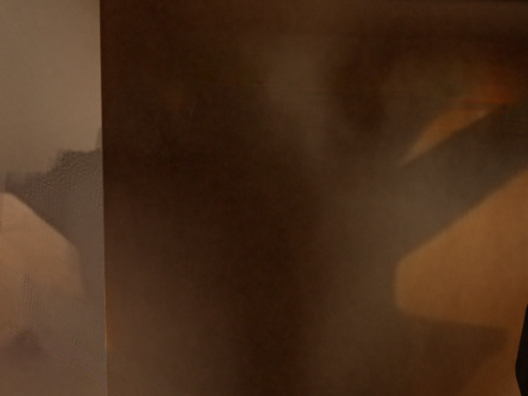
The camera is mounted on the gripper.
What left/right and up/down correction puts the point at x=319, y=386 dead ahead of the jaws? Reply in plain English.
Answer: Shift it 2.2 inches to the right and 8.9 inches down.
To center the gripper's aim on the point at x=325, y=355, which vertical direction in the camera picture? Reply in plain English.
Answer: Should be down.
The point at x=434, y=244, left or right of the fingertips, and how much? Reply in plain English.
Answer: Approximately 4.1 inches to the right.
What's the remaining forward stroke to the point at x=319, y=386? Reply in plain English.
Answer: Approx. 8.4 inches.
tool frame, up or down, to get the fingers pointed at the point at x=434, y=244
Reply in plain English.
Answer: In the gripper frame, the vertical direction toward the point at x=434, y=244 is down.
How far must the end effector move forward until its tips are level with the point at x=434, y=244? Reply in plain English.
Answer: Something like 8.3 inches.
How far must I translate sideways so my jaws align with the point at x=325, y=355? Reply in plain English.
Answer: Close to 2.3 inches to the right.
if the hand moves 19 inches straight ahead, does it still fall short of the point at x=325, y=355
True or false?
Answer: false
